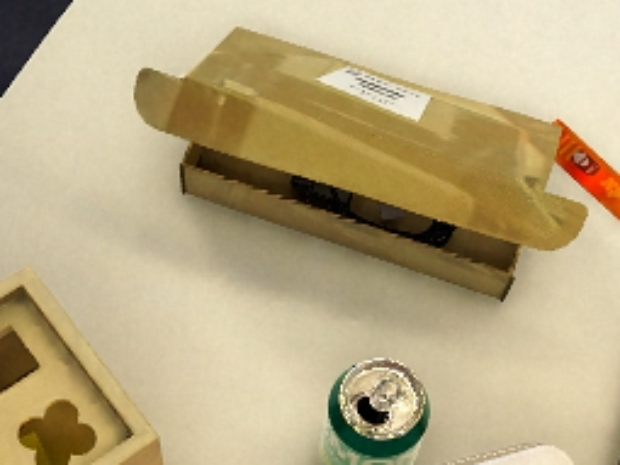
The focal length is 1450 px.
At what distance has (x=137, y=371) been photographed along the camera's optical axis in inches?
40.80

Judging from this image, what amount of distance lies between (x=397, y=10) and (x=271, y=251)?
238mm

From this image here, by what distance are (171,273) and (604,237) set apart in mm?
328

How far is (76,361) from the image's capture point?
2.956ft

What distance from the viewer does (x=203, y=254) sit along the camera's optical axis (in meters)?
1.078

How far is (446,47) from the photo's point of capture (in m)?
1.168

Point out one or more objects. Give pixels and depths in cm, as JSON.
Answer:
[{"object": "cardboard box", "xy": [392, 200], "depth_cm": 99.7}, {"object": "green soda can", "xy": [385, 400], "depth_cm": 90.9}, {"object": "wooden shape sorter box", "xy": [100, 458], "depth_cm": 86.2}]

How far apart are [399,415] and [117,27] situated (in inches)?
16.76

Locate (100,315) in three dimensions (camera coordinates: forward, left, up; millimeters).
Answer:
(1054, 149, -59)

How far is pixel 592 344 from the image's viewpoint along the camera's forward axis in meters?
1.061

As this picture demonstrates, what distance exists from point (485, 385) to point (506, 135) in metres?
0.182

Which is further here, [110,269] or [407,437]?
[110,269]

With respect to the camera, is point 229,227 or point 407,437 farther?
point 229,227

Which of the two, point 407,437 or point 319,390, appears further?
point 319,390

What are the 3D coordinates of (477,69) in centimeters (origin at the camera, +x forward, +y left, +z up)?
(116.0, -13.4, 13.0)

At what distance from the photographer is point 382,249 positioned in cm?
106.8

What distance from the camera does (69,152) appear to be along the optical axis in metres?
1.110

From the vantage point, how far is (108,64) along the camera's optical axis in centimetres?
114.5
